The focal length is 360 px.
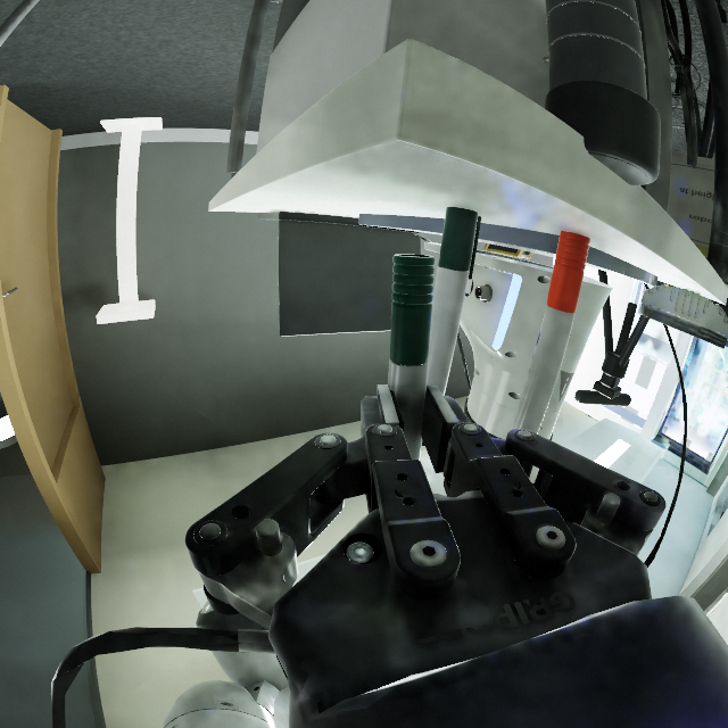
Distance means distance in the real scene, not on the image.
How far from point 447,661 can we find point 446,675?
0.022m

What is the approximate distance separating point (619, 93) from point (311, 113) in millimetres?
100

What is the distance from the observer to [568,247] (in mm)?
156

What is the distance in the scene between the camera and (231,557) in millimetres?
65

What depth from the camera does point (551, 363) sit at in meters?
0.177

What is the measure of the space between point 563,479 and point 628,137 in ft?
0.351

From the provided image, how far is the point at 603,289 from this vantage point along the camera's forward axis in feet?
0.884

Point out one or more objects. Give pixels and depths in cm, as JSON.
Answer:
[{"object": "grey whiteboard eraser", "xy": [666, 299], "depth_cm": 34.2}, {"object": "white marker", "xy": [551, 349], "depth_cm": 17.5}]

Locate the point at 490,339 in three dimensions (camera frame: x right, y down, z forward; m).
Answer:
(0.122, -0.024, 0.329)

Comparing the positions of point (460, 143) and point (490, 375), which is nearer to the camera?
point (460, 143)

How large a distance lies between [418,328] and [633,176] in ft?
0.330

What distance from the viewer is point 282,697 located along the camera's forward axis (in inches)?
8.79

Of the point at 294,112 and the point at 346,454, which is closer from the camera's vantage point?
the point at 346,454

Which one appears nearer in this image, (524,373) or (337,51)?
(337,51)

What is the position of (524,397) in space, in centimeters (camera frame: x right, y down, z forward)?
(9.3, 1.9, 19.2)

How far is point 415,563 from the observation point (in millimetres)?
54

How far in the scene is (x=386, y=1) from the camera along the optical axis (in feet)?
0.498

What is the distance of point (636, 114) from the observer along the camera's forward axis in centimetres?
6.6
